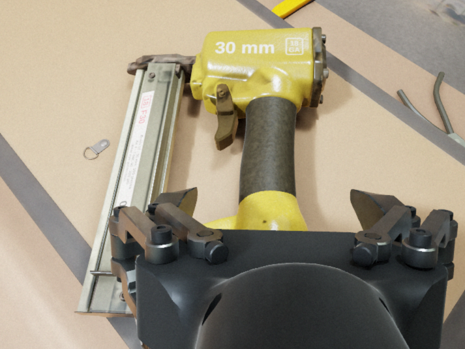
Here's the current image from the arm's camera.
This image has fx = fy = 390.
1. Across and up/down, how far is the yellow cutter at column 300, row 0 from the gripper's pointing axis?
53 mm right, then 174 mm up
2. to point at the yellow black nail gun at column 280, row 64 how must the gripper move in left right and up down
9 mm right, then 76 mm up
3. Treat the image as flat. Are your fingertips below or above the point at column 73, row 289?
above
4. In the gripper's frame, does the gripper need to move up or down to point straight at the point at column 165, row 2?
up
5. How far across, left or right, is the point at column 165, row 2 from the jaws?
107 mm left
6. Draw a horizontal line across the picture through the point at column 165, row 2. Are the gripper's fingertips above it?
no
